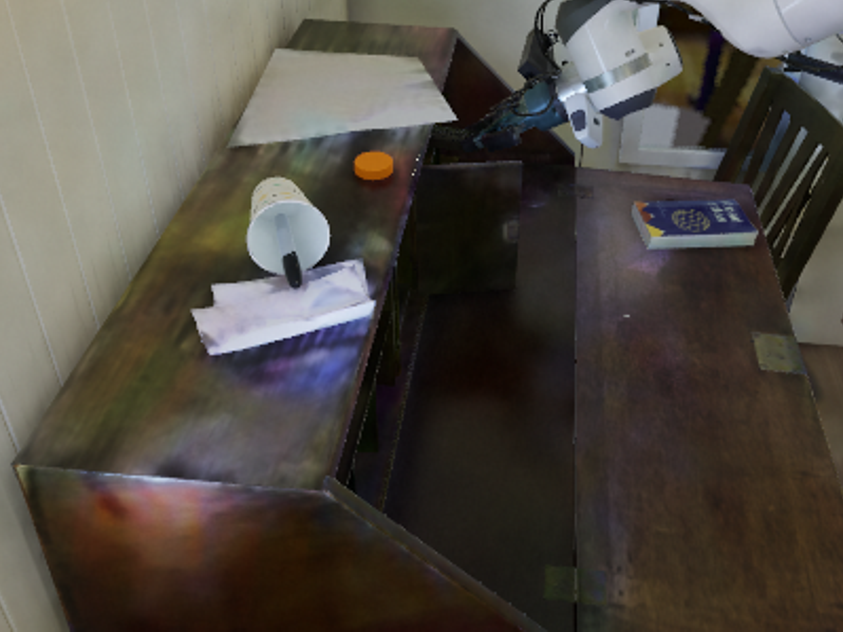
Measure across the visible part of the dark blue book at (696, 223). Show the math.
Real span ≈ 19.9 cm
Edges: (636, 225), (751, 222)
Span in pixels = √((751 - 636)² + (225 - 222)²) = 115 px
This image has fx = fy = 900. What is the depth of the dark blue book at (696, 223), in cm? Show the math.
Distance = focal length × real span / span in pixels = 900 × 19.9 / 115 = 155.7 cm
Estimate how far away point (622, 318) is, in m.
1.356
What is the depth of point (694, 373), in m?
1.270
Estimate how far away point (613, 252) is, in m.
1.491
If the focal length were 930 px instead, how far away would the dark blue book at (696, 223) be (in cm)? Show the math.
Distance = focal length × real span / span in pixels = 930 × 19.9 / 115 = 160.9 cm
